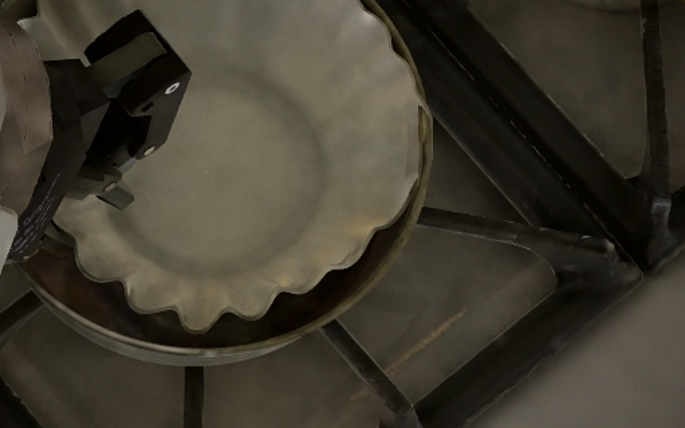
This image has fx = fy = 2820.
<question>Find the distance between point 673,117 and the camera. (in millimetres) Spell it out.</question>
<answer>One thousand one hundred thirty-five millimetres</answer>
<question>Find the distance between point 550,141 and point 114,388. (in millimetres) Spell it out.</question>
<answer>One hundred ninety-two millimetres</answer>
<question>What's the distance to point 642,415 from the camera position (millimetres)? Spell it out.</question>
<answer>One thousand sixty-three millimetres</answer>
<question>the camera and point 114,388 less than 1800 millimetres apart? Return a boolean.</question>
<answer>True</answer>
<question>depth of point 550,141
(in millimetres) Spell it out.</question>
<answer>One thousand eighty-four millimetres</answer>
